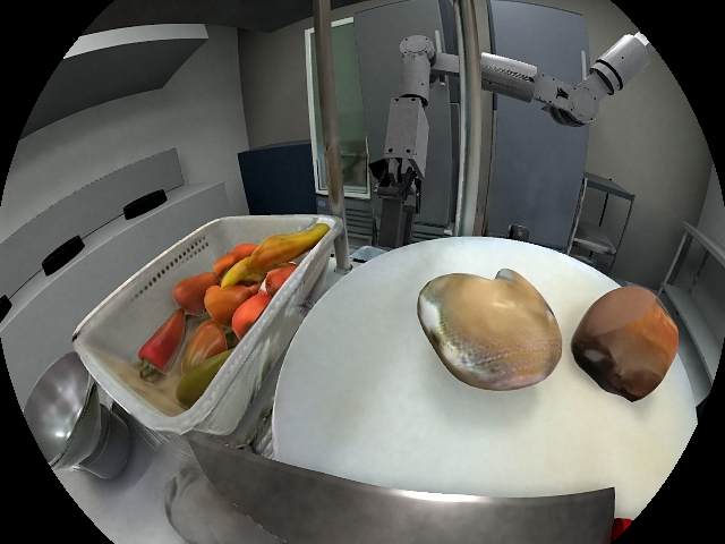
distance from the spot at pixel (x=580, y=356) to the long red pepper at pixel (x=162, y=358): 43.2 cm.
farther of the long red pepper at pixel (x=162, y=358) and the spot at pixel (x=448, y=358): The long red pepper at pixel (x=162, y=358).
the spot at pixel (x=346, y=107) camera depth: 151.0 cm.
